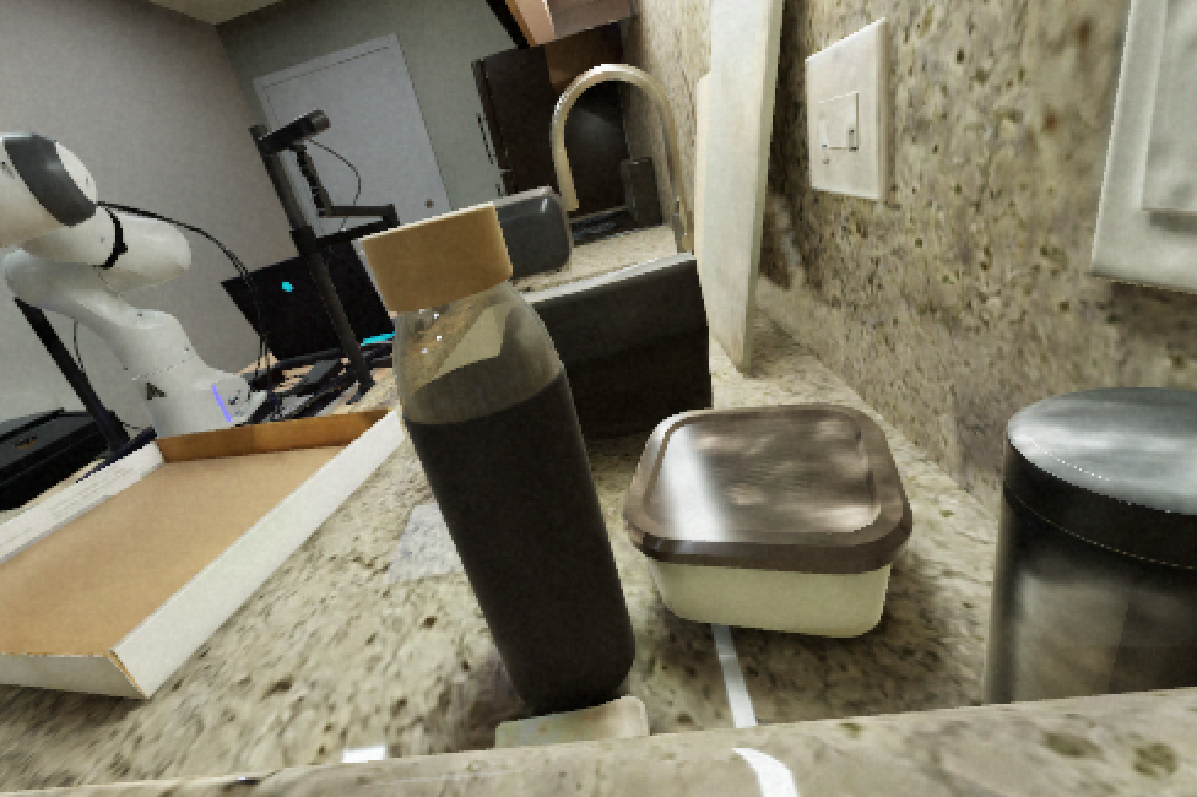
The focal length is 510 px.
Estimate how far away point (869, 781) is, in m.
0.098
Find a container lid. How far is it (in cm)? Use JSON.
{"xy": [795, 491], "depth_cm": 25.5}
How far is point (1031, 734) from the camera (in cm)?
9.9
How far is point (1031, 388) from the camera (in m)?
0.245
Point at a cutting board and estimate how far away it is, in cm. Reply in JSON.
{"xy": [729, 239], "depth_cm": 55.5}
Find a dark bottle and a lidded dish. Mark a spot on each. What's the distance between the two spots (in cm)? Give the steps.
Dark bottle: at (484, 356), depth ≈ 18.2 cm
Lidded dish: at (690, 602), depth ≈ 26.3 cm
Gap in the image plane ≈ 15.2 cm
Depth gap = 26.3 - 18.2 = 8.1 cm
Distance = √(gap in the image plane² + depth gap²) = √(15.2² + 8.1²) = 17.2 cm
